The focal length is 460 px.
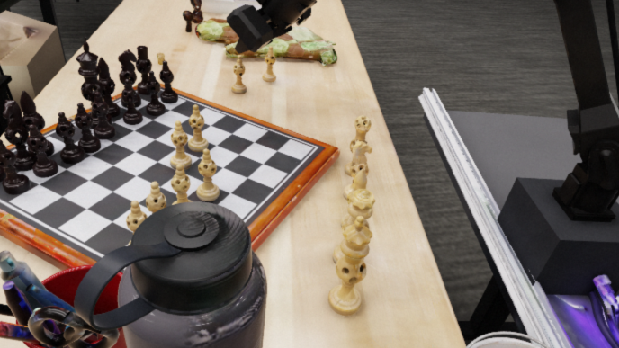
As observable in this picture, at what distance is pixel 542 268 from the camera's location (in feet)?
2.148

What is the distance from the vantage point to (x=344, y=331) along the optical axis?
466 mm

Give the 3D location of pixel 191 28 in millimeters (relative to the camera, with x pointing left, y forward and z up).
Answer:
(273, 1069, 336)

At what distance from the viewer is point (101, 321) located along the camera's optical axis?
225 millimetres

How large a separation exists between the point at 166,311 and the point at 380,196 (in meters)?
0.445

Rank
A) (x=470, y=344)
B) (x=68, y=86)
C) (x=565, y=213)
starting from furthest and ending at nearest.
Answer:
(x=68, y=86), (x=565, y=213), (x=470, y=344)

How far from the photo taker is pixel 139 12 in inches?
44.98

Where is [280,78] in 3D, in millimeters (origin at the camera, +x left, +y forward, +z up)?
(59, 925, 190)

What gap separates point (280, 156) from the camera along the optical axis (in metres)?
0.667

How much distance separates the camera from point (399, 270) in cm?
54.2

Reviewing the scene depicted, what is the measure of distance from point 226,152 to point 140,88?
220 mm

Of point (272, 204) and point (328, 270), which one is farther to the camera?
point (272, 204)

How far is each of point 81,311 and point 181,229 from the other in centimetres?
6.3

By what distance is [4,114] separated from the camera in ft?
1.752

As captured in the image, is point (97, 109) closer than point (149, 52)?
Yes

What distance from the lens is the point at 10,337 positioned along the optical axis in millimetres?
309

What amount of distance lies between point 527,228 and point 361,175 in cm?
31.8
